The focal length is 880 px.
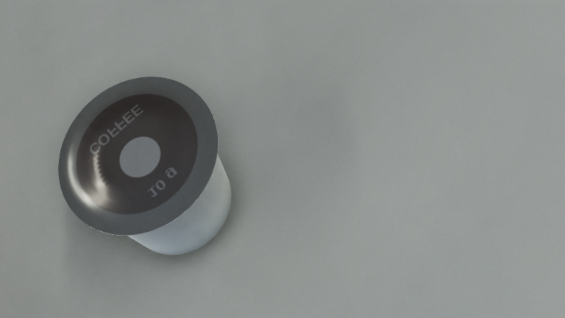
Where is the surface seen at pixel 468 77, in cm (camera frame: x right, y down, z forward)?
(6.2, -2.7, 29.2)

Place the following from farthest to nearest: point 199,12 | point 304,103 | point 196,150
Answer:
1. point 199,12
2. point 304,103
3. point 196,150

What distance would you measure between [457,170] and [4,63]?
177 millimetres

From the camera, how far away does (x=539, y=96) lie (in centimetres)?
28.4

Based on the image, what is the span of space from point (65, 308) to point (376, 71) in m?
0.132

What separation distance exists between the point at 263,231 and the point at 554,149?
0.096 metres

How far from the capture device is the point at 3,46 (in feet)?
1.115

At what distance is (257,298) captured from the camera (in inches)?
11.05

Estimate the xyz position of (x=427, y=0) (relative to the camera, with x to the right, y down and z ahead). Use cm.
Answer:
(5.1, -5.5, 30.5)

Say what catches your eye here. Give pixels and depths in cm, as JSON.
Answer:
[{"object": "coffee pod", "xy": [121, 152], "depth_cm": 25.8}]

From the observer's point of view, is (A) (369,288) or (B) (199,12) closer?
(A) (369,288)

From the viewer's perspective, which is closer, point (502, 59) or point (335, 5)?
point (502, 59)

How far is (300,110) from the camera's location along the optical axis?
11.85 inches

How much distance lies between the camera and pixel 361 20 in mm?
308

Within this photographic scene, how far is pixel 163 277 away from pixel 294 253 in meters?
0.045

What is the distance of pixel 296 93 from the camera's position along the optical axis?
0.997 ft

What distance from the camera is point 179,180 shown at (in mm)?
252

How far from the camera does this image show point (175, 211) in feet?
0.819
